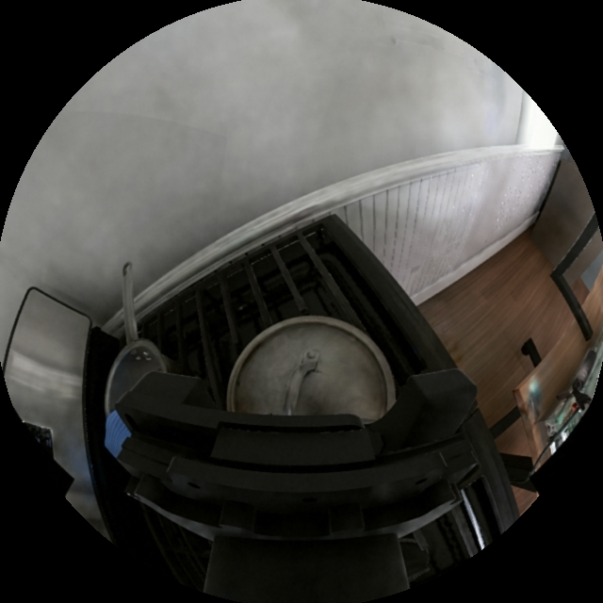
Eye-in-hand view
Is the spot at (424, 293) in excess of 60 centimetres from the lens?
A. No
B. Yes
B
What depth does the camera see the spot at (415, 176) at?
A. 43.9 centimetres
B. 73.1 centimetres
A
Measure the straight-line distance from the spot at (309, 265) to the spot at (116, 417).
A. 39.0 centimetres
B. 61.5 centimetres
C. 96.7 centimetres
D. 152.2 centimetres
A
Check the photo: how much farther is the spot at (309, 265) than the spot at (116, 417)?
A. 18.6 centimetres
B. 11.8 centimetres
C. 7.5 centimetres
A
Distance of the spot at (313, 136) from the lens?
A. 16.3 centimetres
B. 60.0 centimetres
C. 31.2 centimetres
C
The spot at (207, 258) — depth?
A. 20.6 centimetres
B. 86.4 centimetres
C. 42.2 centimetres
C
